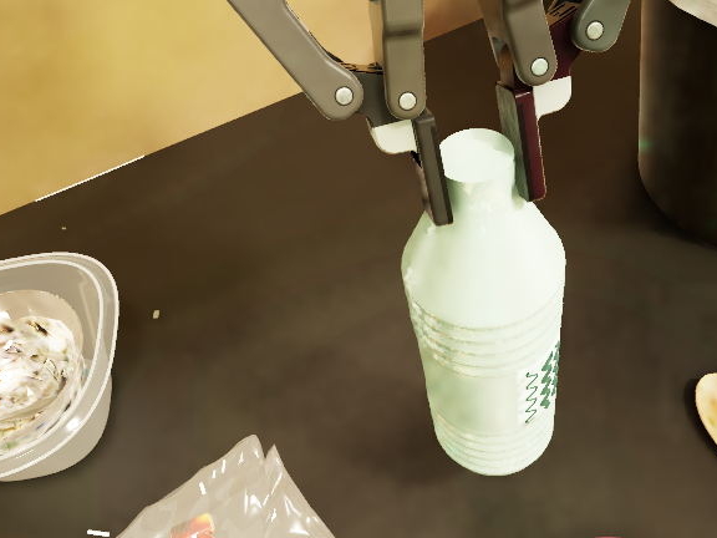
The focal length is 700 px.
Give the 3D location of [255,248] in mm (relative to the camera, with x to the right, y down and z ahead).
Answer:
(-85, -17, 582)

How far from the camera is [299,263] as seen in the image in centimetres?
56.5

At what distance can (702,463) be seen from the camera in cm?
41.9

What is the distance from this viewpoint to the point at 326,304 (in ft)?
1.757

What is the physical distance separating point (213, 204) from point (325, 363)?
201mm

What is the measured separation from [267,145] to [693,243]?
0.376 metres

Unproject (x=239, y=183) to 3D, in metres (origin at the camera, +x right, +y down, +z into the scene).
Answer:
(-0.107, -0.077, 0.634)

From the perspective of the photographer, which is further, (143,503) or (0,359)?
(0,359)

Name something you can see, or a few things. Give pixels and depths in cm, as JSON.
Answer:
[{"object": "bottle", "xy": [472, 290], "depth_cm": 25.0}]

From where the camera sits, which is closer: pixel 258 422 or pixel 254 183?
pixel 258 422

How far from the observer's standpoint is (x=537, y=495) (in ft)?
1.387

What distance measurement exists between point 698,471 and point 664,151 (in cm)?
21.9

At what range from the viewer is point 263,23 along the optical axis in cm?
19.7

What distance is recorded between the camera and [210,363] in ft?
1.700

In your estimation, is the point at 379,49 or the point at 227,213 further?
the point at 227,213

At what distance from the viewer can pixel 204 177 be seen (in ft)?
2.122

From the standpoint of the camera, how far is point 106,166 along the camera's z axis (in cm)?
67.9

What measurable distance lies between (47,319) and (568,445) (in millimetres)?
362
